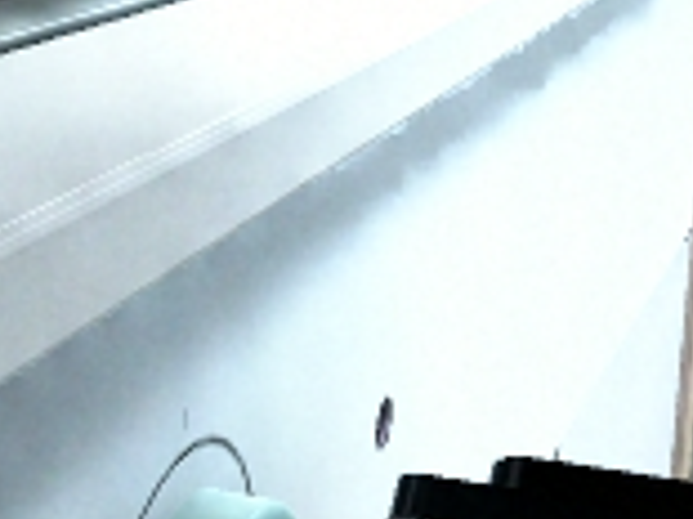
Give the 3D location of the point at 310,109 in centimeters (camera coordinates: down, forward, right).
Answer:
(-1.6, 21.3, -0.4)

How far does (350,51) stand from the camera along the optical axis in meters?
0.231

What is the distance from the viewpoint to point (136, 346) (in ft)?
0.685

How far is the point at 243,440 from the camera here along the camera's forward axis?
0.245m

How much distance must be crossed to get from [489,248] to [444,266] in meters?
0.033

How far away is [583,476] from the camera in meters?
0.227

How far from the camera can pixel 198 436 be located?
23.0 cm

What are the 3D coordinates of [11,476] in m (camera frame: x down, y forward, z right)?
(0.019, 0.184, -0.030)

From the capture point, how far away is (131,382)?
209 millimetres

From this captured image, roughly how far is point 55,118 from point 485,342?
7.53 inches

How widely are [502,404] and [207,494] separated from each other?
169mm

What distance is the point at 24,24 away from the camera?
22.4cm

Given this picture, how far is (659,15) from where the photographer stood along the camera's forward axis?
1.734ft

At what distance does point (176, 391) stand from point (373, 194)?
7.2 centimetres

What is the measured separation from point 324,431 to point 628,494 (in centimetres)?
6.3

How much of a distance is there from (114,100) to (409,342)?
12.6cm

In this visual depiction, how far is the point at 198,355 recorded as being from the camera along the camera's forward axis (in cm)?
22.7

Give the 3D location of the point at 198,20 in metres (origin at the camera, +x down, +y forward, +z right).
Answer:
(-0.030, 0.247, -0.018)
